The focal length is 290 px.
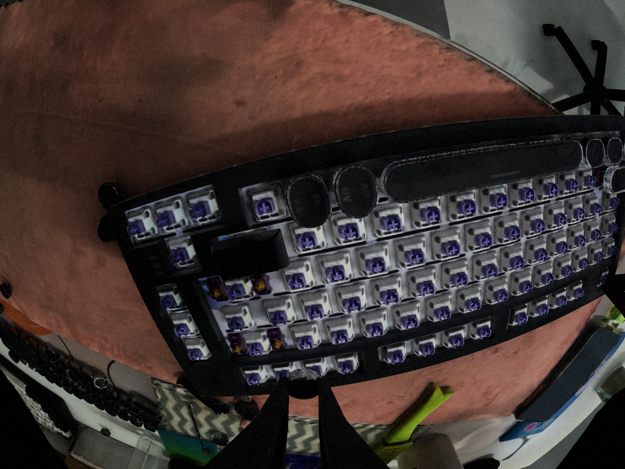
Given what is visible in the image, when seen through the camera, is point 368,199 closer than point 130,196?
Yes

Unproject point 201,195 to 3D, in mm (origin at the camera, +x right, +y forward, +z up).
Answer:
(-50, 122, 18)

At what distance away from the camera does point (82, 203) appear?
143 mm

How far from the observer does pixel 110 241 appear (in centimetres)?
13.9

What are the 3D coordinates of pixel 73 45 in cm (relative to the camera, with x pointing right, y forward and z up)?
(-14.4, 10.3, 11.4)

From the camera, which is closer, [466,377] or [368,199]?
[368,199]

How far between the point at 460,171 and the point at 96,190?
0.642ft

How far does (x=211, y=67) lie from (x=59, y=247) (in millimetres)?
170

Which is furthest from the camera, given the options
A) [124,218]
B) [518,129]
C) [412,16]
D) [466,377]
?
[412,16]

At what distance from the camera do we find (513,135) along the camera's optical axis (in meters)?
0.109

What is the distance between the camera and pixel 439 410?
22.7 cm

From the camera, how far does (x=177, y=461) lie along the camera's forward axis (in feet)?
0.890

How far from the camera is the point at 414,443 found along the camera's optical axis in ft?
0.835

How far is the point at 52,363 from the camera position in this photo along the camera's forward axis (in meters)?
0.205

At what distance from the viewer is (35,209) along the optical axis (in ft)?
0.470

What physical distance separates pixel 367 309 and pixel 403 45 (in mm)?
136
